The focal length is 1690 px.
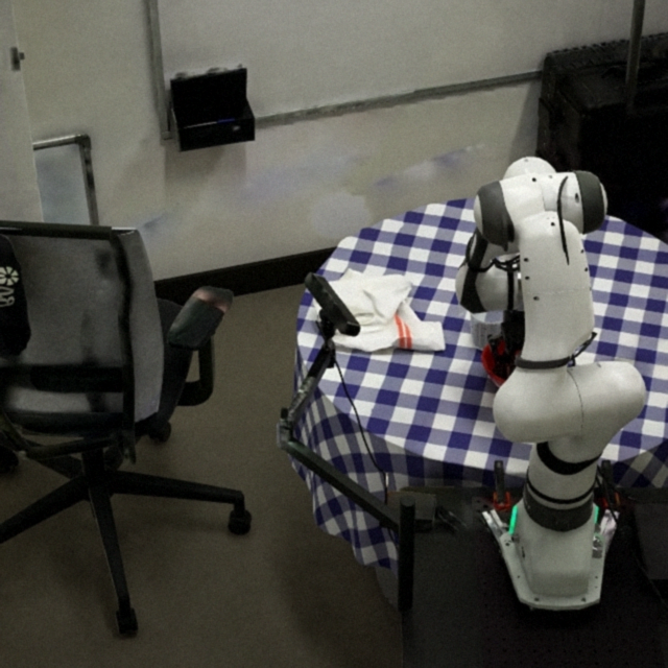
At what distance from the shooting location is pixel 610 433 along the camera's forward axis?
276.9 centimetres

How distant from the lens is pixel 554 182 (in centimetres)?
276.0

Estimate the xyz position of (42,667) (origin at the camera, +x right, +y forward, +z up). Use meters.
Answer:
(-0.655, 3.798, -0.748)

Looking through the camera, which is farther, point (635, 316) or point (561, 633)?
point (635, 316)

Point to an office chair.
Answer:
[113,391]

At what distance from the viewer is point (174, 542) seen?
4091mm

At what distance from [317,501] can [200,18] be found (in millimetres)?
1381

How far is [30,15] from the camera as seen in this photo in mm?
4135

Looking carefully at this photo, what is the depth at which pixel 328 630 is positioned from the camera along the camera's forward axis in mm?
3868

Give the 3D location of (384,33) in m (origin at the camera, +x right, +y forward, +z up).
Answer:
(0.133, 4.445, 0.788)

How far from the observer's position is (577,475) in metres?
2.81

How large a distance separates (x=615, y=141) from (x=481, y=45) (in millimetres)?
442

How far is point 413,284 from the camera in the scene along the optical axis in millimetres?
3658

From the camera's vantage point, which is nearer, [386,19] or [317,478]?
[317,478]

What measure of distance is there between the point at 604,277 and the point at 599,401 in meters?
0.98

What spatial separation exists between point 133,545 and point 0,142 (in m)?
1.01

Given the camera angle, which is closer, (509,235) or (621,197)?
(509,235)

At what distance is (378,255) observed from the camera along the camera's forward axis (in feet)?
12.27
